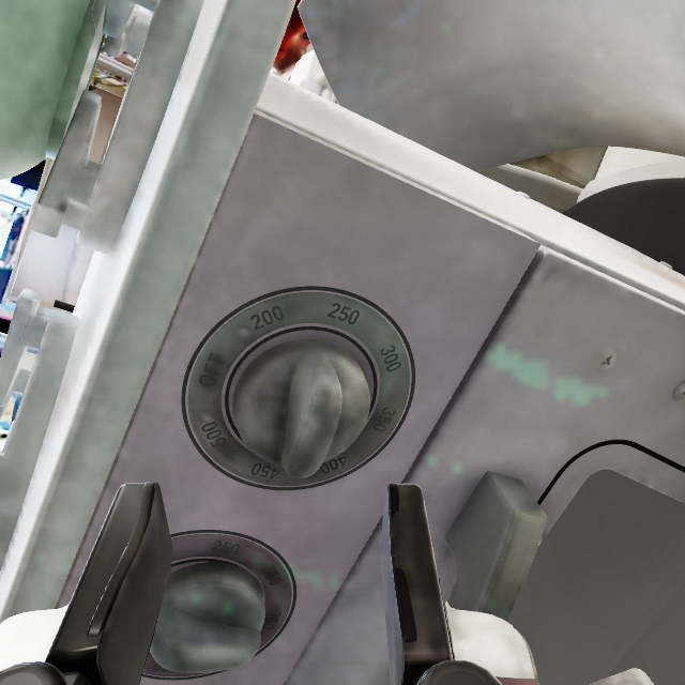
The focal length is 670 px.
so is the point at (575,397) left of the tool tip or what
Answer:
No
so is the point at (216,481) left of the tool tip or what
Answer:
Yes
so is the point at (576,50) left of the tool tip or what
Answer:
No
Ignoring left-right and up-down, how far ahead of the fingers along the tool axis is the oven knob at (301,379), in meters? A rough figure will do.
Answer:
Something like 0.03 meters.
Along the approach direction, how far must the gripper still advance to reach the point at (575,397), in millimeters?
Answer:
Close to 59 millimeters.
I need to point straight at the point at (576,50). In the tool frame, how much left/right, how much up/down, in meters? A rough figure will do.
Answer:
It's 0.15 meters right and 0.05 meters up in the gripper's frame.
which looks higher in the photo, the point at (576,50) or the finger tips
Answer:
The point at (576,50) is higher in the photo.
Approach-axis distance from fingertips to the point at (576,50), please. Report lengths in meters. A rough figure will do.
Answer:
0.32 meters.
